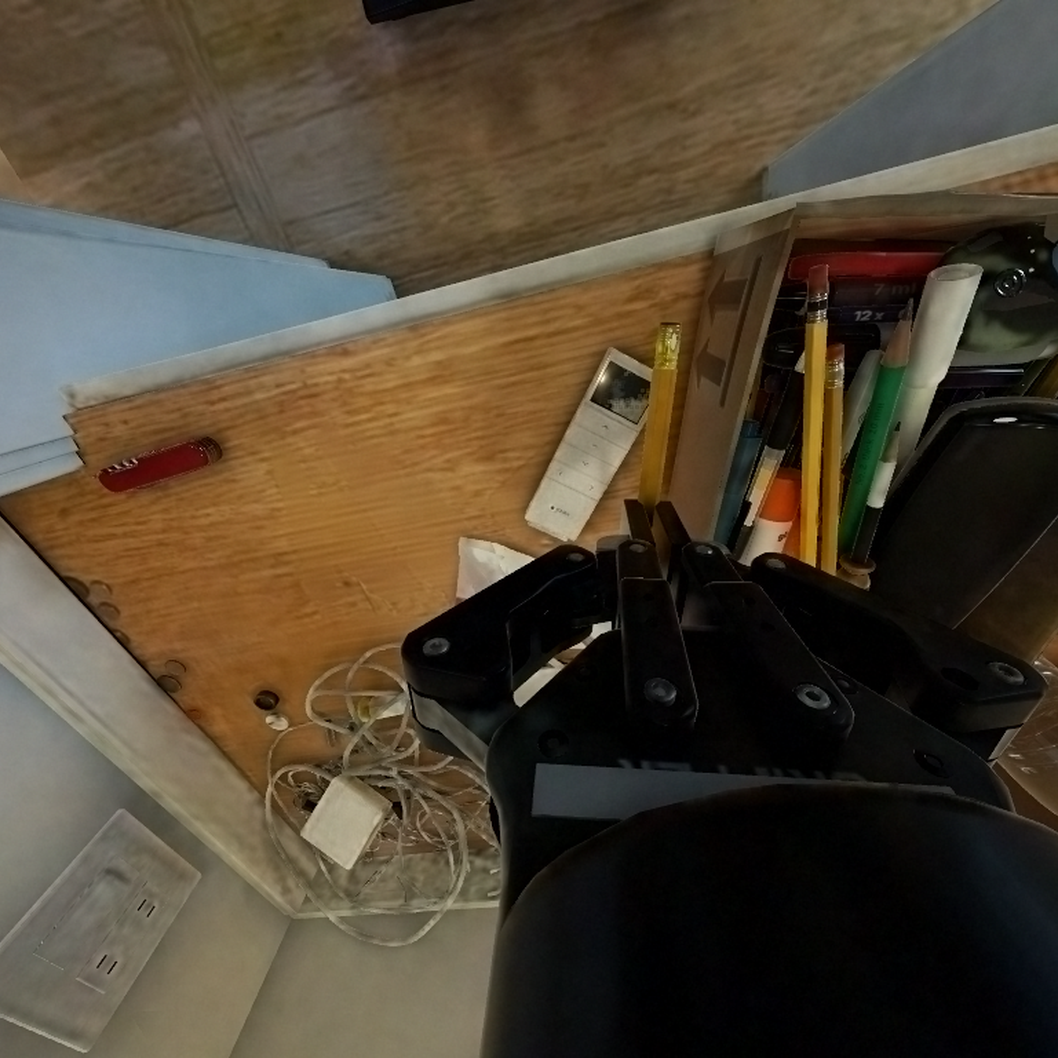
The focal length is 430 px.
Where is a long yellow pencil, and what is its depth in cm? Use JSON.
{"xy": [814, 445], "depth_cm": 20.4}
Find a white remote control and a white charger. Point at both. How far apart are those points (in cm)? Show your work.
White remote control: pixel (557, 496), depth ≈ 30.2 cm
White charger: pixel (349, 814), depth ≈ 45.7 cm
Difference in the image plane ≈ 39.7 cm
Depth difference = 45.7 - 30.2 = 15.5 cm
Total distance = sqrt(difference in the image plane^2 + depth difference^2) = sqrt(39.7^2 + 15.5^2) = 42.6 cm
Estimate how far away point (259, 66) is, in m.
0.75
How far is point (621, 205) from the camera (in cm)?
82.7
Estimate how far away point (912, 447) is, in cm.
21.7
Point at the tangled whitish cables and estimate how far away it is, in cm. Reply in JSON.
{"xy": [398, 809], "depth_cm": 48.8}
